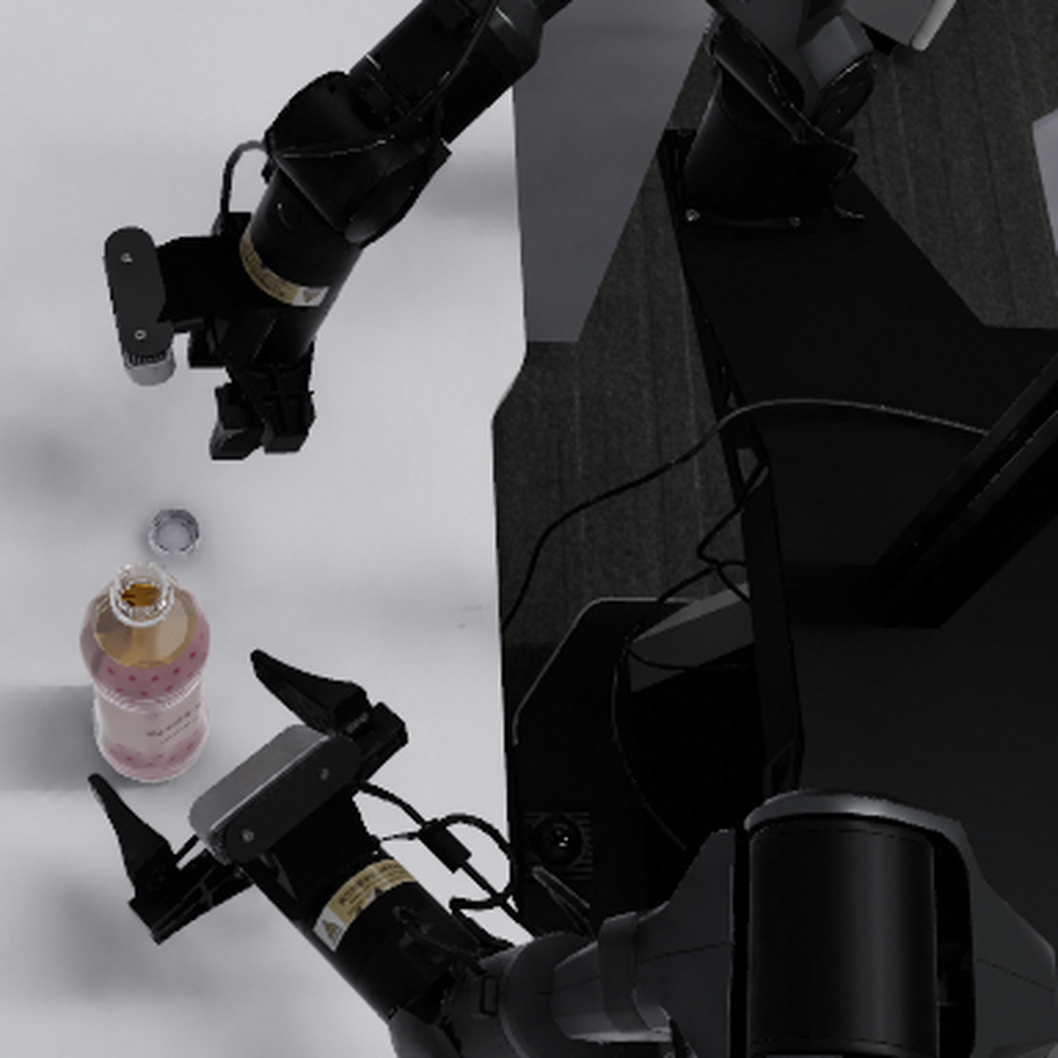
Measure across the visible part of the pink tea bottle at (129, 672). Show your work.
True size ≈ 5.7 cm
Opposite edges: (88, 672), (203, 672)
Size in the image = 203 - 88 = 115 px
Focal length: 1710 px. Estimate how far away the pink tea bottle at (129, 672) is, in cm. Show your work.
Depth = focal length * true size / size in the image = 1710 * 5.7 / 115 = 84.8 cm
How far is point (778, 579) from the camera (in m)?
1.073
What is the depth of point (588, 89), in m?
1.545
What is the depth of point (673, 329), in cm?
204.0
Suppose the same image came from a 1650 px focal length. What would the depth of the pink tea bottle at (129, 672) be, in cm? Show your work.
Depth = focal length * true size / size in the image = 1650 * 5.7 / 115 = 81.8 cm
